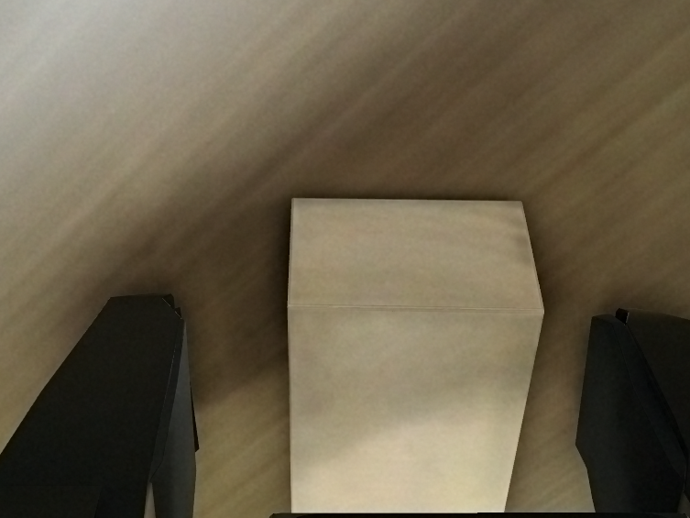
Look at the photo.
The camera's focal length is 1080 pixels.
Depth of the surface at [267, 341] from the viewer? 145 mm
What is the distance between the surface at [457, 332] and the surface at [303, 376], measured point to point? 19 mm
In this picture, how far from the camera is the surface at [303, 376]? 126 mm
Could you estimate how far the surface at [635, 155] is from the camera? 131 mm
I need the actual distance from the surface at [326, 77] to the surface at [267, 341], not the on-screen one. 39 mm
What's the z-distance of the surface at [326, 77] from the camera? 125 mm
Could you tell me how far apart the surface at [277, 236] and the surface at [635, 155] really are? 45 mm
